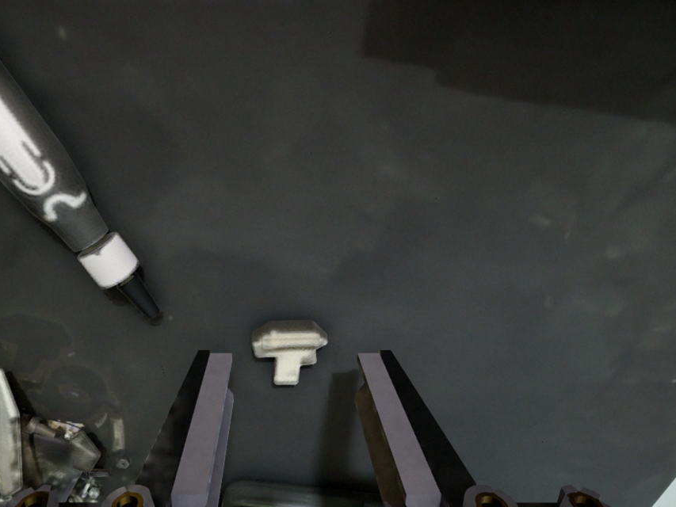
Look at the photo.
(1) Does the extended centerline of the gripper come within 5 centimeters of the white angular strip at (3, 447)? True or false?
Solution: False
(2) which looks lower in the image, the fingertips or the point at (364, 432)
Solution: The point at (364, 432)
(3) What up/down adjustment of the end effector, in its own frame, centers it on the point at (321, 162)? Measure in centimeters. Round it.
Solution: Up: 7 centimeters
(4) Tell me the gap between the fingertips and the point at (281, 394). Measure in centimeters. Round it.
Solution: 5 centimeters
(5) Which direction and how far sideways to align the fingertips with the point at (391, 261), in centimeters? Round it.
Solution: Right: 4 centimeters
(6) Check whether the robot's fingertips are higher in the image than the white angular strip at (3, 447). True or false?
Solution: True
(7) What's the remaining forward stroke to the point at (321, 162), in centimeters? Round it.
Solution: 2 centimeters
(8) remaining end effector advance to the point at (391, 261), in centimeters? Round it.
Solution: 3 centimeters
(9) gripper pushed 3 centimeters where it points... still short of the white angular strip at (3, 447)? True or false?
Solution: False
